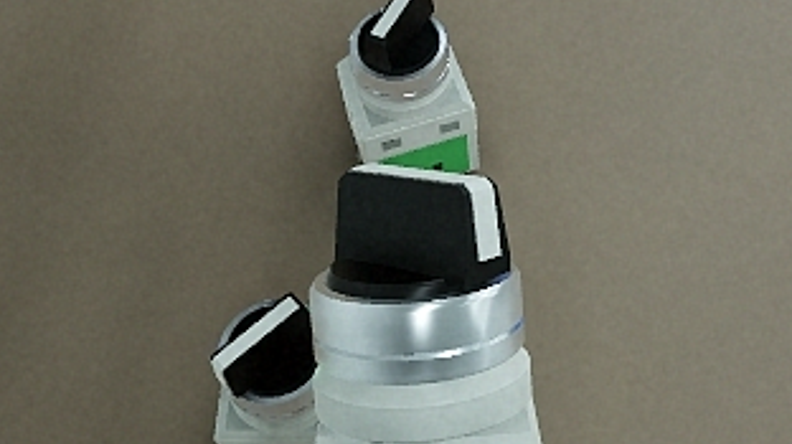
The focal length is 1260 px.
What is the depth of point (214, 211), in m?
0.397
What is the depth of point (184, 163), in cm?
40.8
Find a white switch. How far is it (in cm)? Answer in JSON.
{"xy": [450, 376], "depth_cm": 15.8}
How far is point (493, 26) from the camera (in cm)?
43.5
